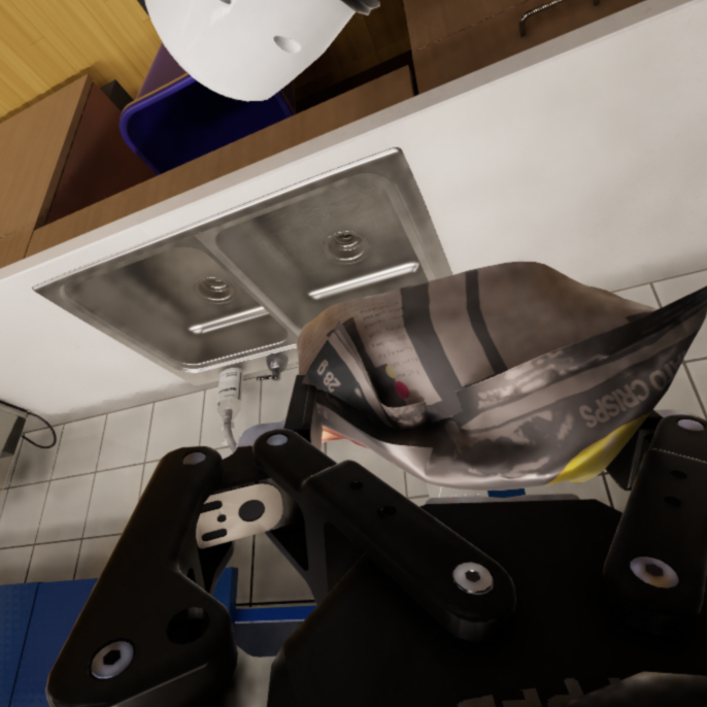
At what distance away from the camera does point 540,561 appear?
8.1 centimetres

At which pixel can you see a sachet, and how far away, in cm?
[526, 409], 12.4 cm

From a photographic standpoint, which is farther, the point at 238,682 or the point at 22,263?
the point at 22,263

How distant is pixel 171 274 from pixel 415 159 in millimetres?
707

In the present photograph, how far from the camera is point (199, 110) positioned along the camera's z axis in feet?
4.611

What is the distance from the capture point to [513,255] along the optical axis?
1.017m

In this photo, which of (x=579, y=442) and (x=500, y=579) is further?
(x=579, y=442)

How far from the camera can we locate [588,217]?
934 mm

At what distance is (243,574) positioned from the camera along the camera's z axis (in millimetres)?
1187

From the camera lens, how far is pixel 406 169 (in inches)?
31.75

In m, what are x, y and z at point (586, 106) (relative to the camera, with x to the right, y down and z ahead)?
(0.339, -0.359, 0.731)

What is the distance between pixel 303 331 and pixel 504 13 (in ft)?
2.806

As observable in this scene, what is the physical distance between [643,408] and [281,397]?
129.6 cm

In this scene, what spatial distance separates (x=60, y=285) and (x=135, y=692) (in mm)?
1145

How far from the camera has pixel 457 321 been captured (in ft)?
0.448

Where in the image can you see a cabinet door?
[25,175]

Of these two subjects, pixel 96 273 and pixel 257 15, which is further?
pixel 96 273

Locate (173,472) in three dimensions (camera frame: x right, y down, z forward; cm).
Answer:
(-3.8, 2.5, 10.3)

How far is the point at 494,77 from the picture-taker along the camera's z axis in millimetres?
692
